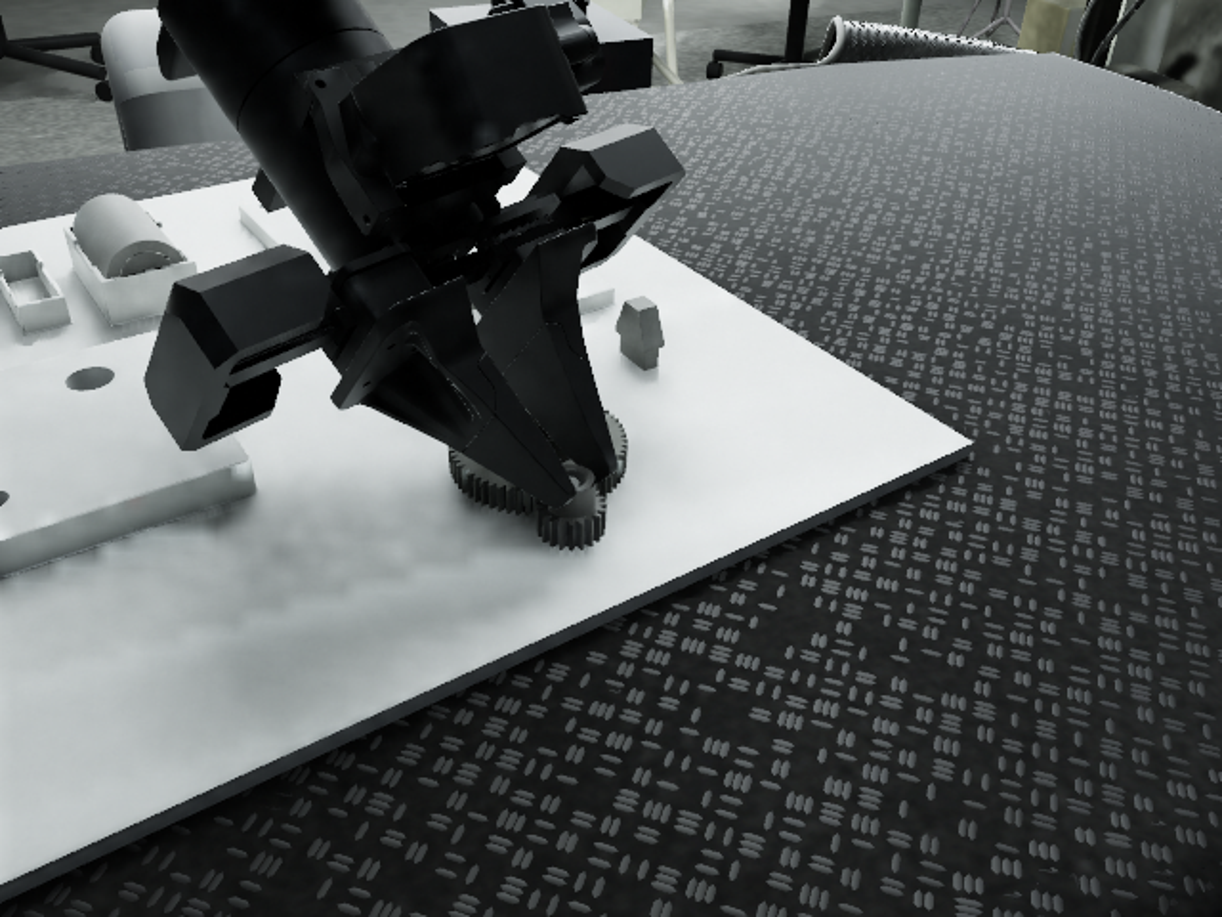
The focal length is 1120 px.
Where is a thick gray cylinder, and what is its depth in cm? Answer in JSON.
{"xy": [134, 239], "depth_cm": 46.3}
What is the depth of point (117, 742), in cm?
29.2
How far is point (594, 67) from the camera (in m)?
0.328
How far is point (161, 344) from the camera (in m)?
0.298
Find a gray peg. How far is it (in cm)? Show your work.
Location: (634, 323)
Edge pixels: (632, 298), (646, 370)
Apparent size = sqrt((646 - 632)^2 + (370 - 298)^2) = 73 px
True size: about 2.9 cm
Distance = focal length * true size / apparent size = 1120 * 2.9 / 73 = 44.5 cm
